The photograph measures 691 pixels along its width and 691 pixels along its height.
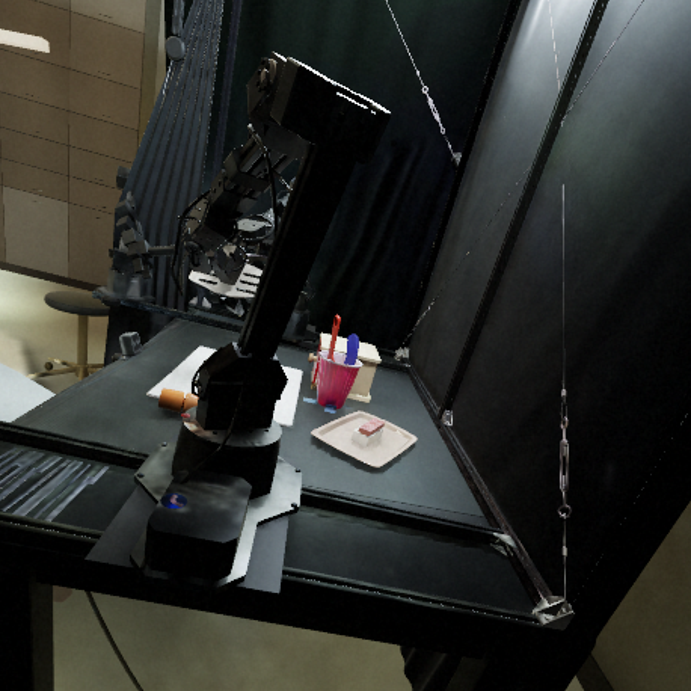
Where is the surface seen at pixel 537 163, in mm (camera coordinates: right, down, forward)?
(362, -323, 929)

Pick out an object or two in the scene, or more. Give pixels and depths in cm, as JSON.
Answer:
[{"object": "red cup", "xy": [334, 388], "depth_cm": 95.5}, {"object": "pinkish beige tray", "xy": [338, 436], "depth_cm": 84.1}]

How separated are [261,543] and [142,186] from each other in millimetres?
1267

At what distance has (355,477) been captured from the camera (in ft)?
2.330

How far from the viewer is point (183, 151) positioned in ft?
4.524

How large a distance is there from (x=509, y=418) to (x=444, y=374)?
1.317 feet

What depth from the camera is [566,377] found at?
64.4 centimetres

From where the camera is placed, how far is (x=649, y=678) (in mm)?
1088

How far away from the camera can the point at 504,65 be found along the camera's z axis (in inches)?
55.52

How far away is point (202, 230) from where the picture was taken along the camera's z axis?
577 millimetres

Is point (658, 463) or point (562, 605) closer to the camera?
point (658, 463)

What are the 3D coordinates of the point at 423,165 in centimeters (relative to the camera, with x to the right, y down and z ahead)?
(23.6, -52.6, 150.6)

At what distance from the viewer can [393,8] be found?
1428 mm

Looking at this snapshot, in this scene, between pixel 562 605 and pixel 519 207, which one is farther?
pixel 519 207

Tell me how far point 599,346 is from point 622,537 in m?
0.259

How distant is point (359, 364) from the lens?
3.268ft

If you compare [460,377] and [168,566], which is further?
[460,377]

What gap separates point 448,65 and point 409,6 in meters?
0.182
